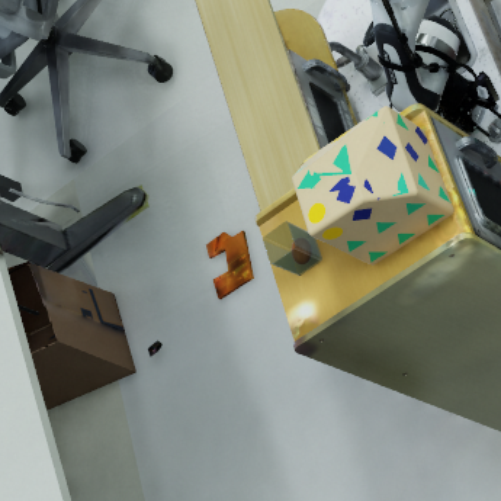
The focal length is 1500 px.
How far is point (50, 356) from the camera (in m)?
4.071
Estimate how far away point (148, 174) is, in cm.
438.9
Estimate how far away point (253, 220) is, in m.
4.121
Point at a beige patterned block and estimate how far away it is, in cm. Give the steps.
Location: (357, 179)
Edge pixels: (337, 138), (407, 243)
Apparent span = sqrt((407 - 337)^2 + (243 - 138)^2) = 126 px
Physical span ≈ 20.8 cm
Depth = focal length * physical span / apparent span = 1500 * 20.8 / 126 = 247.6 cm
